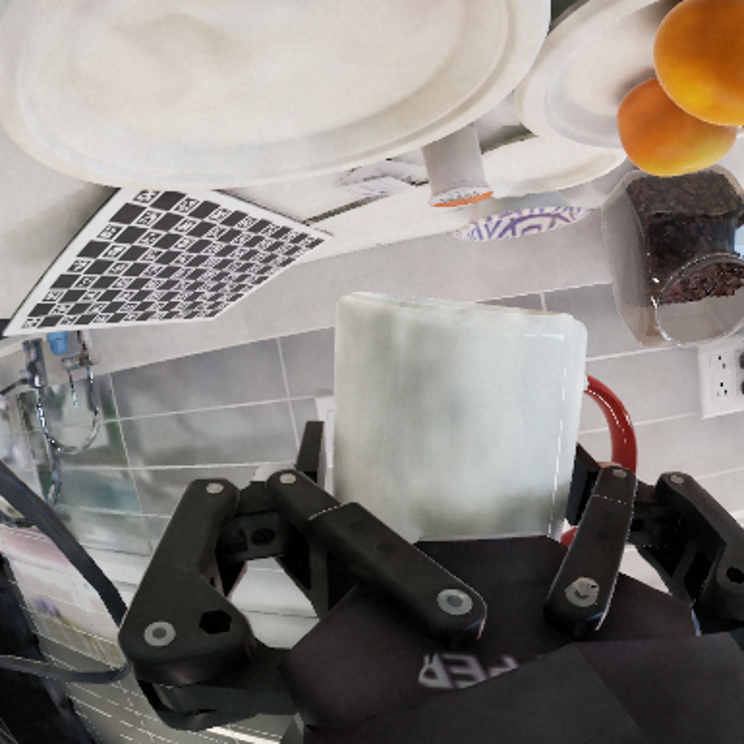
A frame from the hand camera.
How far off are the gripper fingertips from the small cup at (457,180)?
about 16.3 cm
Camera-to-checkered marker board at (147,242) range?
about 29.6 cm
I need to point straight at the checkered marker board. How much left/right, how much up/down?
18.2 cm left, 7.1 cm up
Which way and how far, horizontally and vertically, to line the fingers up with the jar at (692,269)?
25.7 cm right, 5.7 cm up
